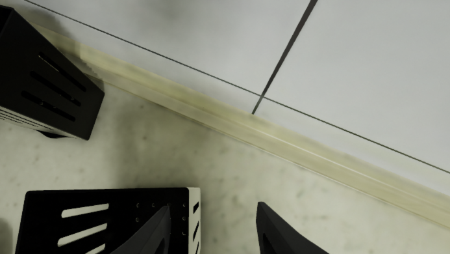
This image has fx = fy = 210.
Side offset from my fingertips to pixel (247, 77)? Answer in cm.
right by 2.5cm

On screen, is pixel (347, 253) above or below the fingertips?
below

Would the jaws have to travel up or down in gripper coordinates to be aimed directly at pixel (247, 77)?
up

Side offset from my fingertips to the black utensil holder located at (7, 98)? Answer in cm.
left by 13.7cm

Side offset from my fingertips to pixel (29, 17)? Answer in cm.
left by 17.9cm

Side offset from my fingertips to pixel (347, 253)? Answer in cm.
right by 14.1cm

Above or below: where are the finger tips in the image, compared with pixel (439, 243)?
above

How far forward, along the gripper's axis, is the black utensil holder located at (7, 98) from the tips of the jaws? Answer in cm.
5.9cm

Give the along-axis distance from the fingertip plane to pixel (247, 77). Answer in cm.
6.8cm

